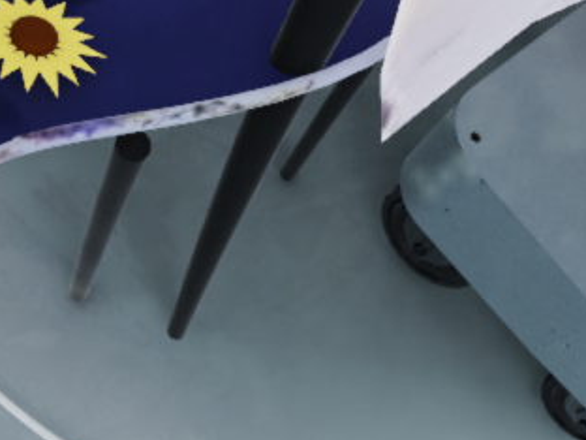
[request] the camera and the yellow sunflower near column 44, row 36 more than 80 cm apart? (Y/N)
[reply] N.
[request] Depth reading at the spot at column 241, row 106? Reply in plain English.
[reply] Close to 43.1 cm.
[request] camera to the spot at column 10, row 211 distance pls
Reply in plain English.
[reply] Around 83.8 cm.
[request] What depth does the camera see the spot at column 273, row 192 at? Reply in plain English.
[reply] The spot at column 273, row 192 sits about 96.4 cm away.
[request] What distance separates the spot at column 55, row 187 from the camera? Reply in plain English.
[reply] That's 87.1 cm.
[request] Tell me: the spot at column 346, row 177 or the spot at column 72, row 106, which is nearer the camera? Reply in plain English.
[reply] That would be the spot at column 72, row 106.
